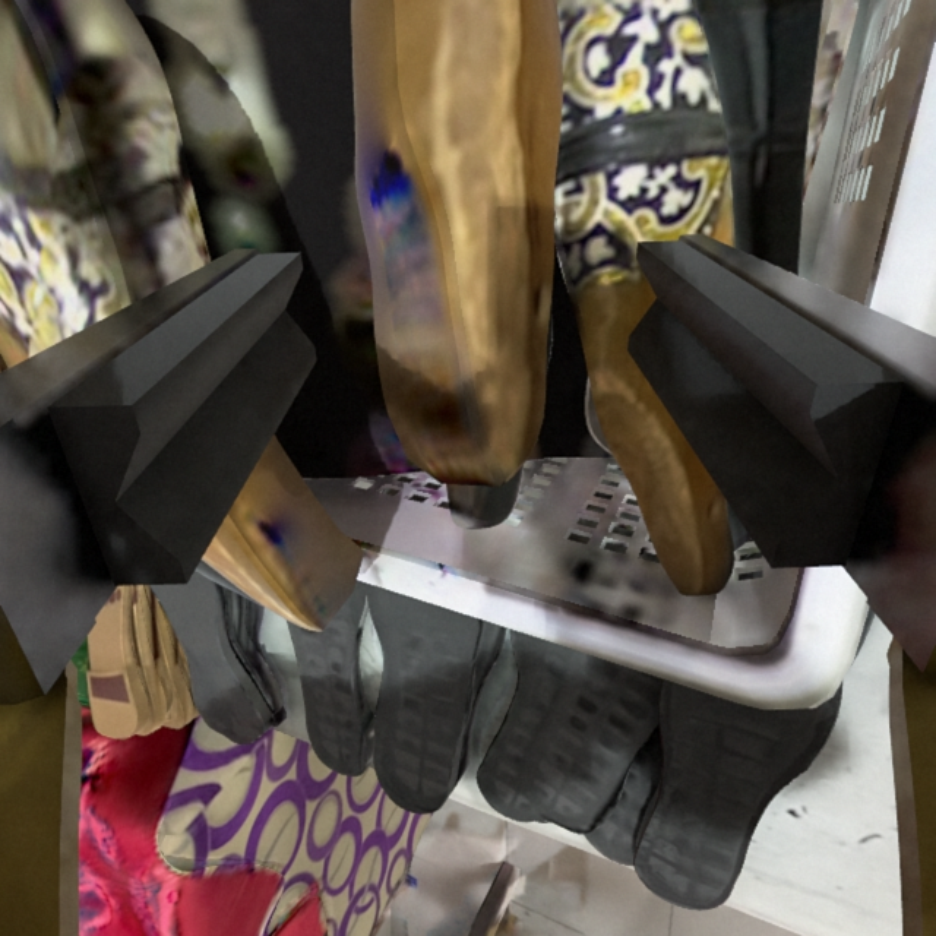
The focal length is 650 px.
1. what sideways move puts the gripper in line with the grey outsole seen at column 446, row 645? I need it in cm. Answer in a sentence.
The lateral shift required before the jaws line up with the grey outsole seen at column 446, row 645 is 1.3 centimeters to the left.
2. gap between jaw tips and the surface at column 876, row 882? I need it in cm. Reply in plain English.
Distance from the fingertips to the surface at column 876, row 882: 42.0 centimeters.
3. How far should I advance the hand so its fingertips are level with the grey outsole seen at column 446, row 645? I need it in cm. Answer in a sentence.
Along the tool axis, the grey outsole seen at column 446, row 645 sits beyond the tool tip by 18.1 centimeters.
4. Is the surface at column 920, row 31 positioned to the left or right of the gripper in this frame? Answer in a sentence.
From the hand's current position, the surface at column 920, row 31 is to the right.
5. camera to the surface at column 480, row 623 distance pls
I need it in cm. Answer in a sentence.
The camera sees the surface at column 480, row 623 at a depth of 40.0 centimeters.
